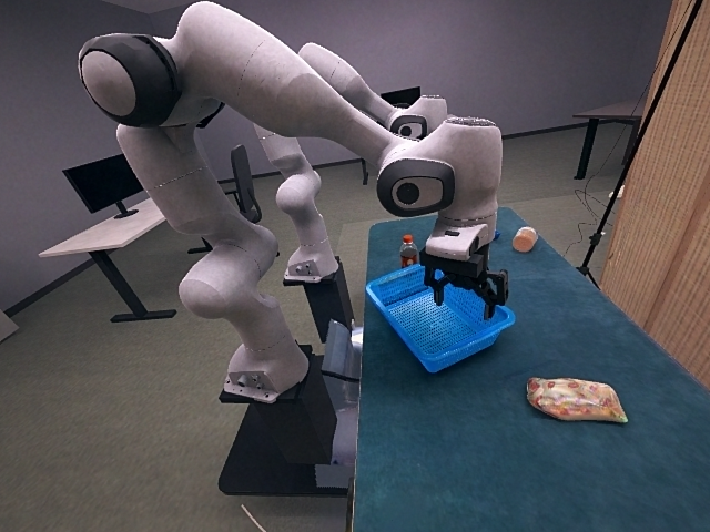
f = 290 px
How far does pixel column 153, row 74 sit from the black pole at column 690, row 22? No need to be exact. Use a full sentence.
In the real scene, the black pole at column 690, row 22 and pixel column 153, row 74 are separated by 176cm, point to point.
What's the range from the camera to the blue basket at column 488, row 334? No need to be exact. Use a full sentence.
The camera is separated from the blue basket at column 488, row 334 by 65cm.
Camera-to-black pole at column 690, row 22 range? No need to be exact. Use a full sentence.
The picture puts the black pole at column 690, row 22 at a depth of 106cm.
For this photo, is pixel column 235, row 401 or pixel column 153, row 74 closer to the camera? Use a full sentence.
Between pixel column 235, row 401 and pixel column 153, row 74, the lens is nearest to pixel column 153, row 74.
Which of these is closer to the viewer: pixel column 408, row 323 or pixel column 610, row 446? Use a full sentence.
In the comparison between pixel column 408, row 323 and pixel column 610, row 446, the closer to the camera is pixel column 610, row 446.
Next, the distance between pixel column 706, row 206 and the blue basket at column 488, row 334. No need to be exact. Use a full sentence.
The estimated distance from the blue basket at column 488, row 334 to pixel column 706, row 206 is 113cm.
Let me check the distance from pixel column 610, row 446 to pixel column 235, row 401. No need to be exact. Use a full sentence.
As the crow flies, pixel column 610, row 446 to pixel column 235, row 401 is 79cm.
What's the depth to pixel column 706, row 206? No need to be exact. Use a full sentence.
The distance between the lens and pixel column 706, row 206 is 106cm.
